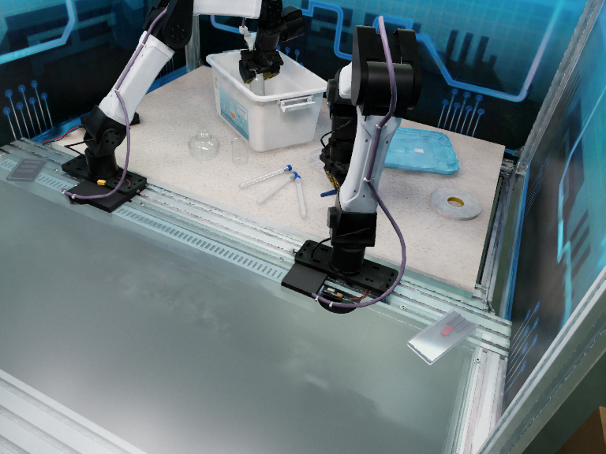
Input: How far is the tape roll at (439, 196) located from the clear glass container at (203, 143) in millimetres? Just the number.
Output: 610
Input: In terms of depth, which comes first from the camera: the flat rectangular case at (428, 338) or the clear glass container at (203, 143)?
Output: flat rectangular case
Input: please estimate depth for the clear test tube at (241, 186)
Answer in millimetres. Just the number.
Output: 1120
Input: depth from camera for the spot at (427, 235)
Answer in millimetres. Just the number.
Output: 1058
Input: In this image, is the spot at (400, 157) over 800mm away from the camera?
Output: yes
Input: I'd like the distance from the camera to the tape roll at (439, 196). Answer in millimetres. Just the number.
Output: 1168
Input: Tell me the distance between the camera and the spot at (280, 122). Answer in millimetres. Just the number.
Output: 1230
